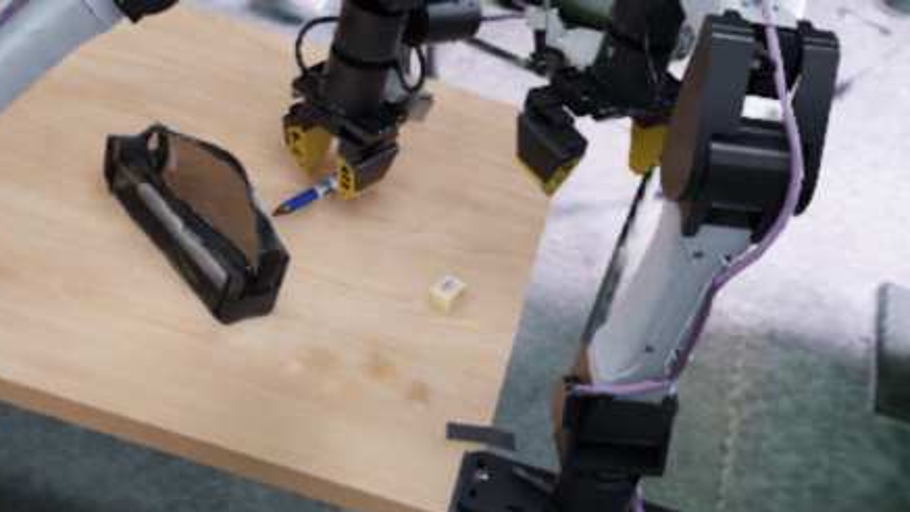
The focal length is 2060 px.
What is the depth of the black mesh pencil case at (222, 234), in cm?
181.9
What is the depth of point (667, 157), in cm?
139.8
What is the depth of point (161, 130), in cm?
179.5
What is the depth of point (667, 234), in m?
1.432
